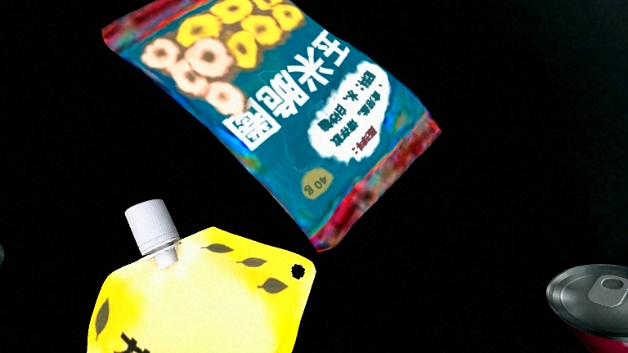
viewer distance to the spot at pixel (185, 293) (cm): 11.3
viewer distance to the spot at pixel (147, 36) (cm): 13.5
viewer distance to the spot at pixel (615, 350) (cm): 12.2
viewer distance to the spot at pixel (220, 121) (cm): 11.3
